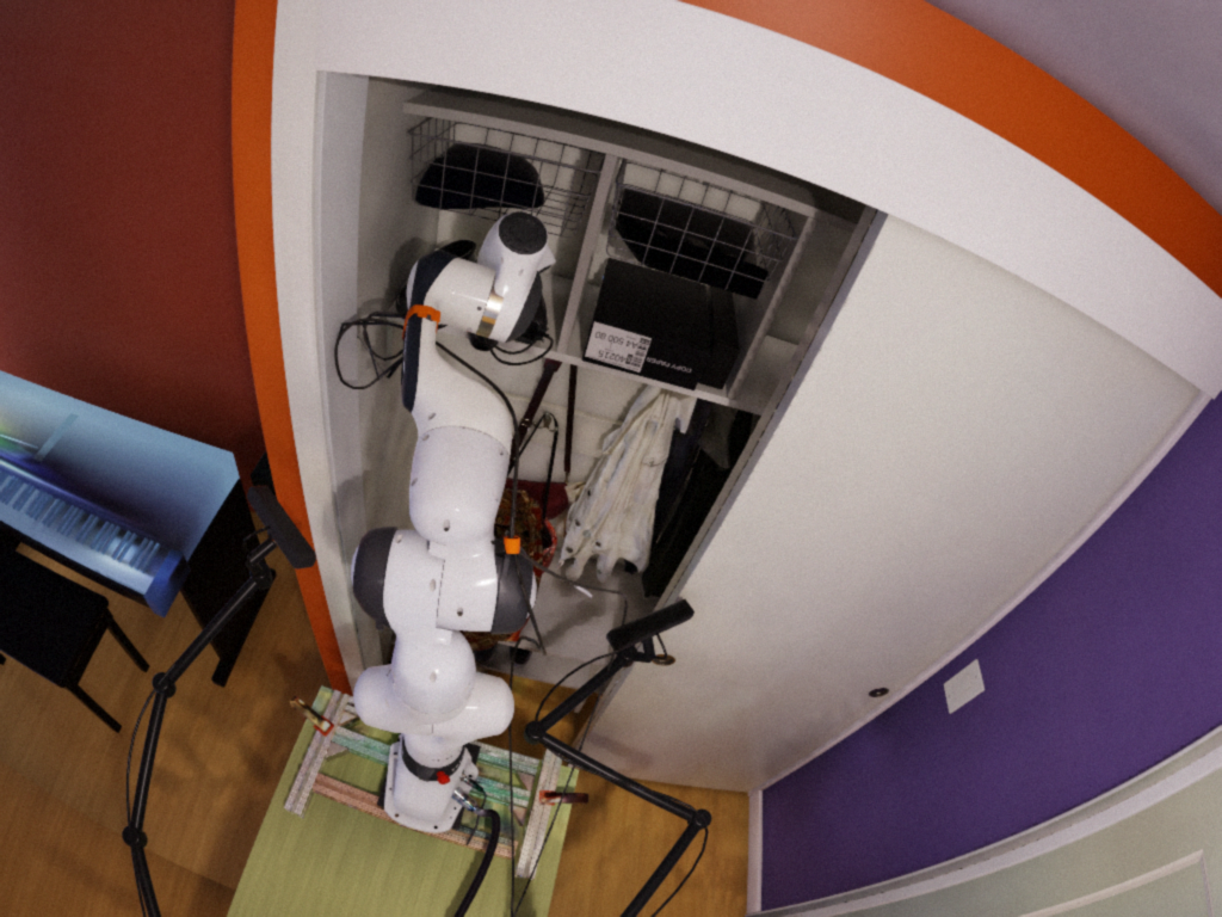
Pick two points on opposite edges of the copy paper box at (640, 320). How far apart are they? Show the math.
Physical span ≈ 22.5 cm
Edge pixels: (594, 308), (708, 339)
Span in pixels = √((708 - 594)² + (339 - 308)²) = 118 px
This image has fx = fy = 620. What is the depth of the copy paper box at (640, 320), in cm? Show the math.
Depth = focal length × physical span / span in pixels = 620 × 22.5 / 118 = 118.2 cm
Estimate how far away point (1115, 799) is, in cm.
64.1
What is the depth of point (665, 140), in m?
0.967
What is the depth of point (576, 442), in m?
1.689
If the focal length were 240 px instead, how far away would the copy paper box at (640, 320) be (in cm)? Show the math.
Depth = focal length × physical span / span in pixels = 240 × 22.5 / 118 = 45.8 cm
